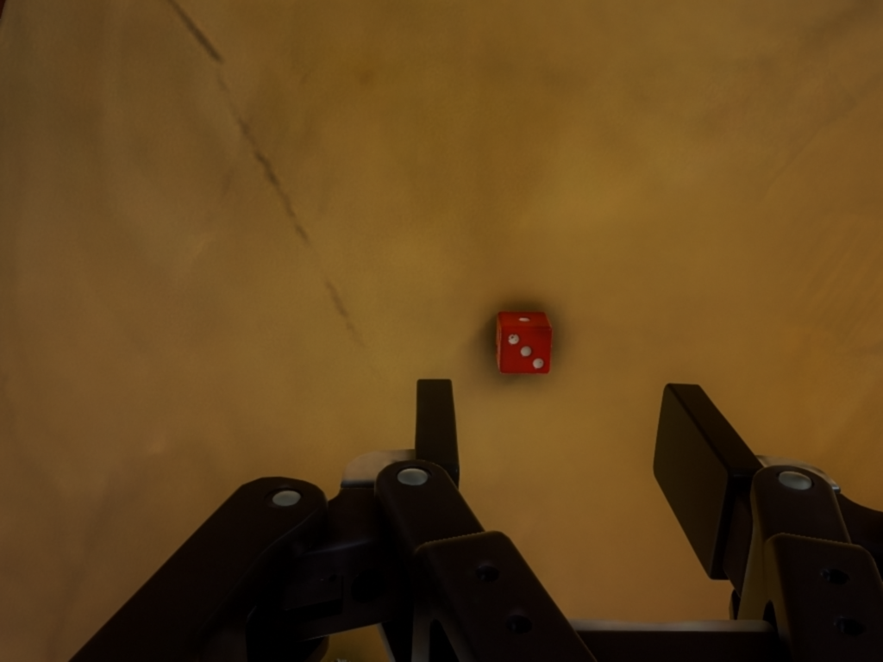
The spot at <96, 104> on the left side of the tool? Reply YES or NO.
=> YES.
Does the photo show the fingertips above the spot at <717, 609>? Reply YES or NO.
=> YES.
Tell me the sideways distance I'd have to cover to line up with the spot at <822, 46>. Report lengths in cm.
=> About 7.9 centimeters right, I think.
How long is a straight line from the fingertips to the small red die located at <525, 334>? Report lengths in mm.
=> 58 millimeters away.
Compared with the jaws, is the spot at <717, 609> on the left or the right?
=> Right, no doubt.
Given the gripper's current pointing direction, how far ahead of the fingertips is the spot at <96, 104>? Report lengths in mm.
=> Estimated 73 millimeters.
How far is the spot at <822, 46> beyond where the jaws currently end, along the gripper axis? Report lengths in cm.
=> 7.2 centimeters from the fingertips.
